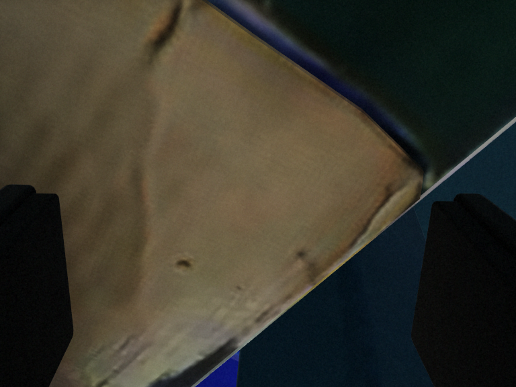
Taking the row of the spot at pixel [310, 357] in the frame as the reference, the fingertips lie above it.
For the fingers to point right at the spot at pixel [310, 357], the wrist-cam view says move down.
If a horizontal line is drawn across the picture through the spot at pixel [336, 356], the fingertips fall above it.
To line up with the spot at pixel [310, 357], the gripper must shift right.
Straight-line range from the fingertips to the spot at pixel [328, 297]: 327 millimetres.
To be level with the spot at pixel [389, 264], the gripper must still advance 324 millimetres.
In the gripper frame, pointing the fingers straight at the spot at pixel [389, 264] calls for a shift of 121 millimetres right and 180 millimetres down.
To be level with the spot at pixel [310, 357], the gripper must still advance 232 millimetres.
